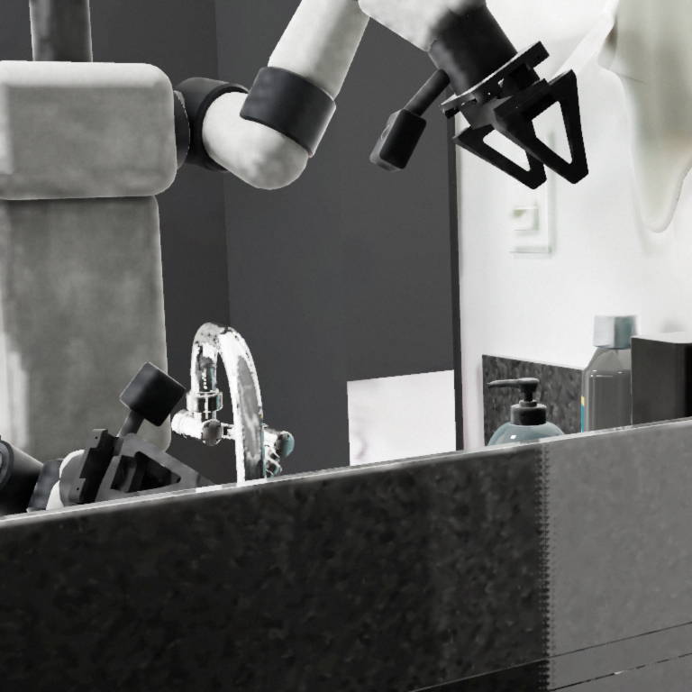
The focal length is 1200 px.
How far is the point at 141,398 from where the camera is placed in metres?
1.029

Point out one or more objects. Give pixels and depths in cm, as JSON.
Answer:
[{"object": "chrome faucet extender", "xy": [202, 418], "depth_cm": 88.3}]

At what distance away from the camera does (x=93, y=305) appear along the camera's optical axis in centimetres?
123.7

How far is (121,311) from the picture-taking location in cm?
125.1

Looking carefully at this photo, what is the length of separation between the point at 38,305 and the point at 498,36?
557mm

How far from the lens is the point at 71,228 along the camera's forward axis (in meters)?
1.220

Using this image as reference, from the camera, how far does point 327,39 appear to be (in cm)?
122.0

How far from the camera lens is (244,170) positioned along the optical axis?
1.225 m

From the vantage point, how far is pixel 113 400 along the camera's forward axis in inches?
49.42

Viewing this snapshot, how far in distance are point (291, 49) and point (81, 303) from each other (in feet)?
1.101

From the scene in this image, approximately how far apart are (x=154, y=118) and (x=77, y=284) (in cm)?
18.6

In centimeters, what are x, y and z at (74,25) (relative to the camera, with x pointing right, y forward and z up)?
(-27.5, 122.0, 32.4)

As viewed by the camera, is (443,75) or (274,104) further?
(274,104)

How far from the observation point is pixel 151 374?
1031 millimetres

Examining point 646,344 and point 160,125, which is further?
point 160,125

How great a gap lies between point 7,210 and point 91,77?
15.5 centimetres

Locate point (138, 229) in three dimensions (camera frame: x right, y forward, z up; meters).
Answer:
(-0.216, 1.252, 0.121)

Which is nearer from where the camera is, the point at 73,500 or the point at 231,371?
the point at 231,371
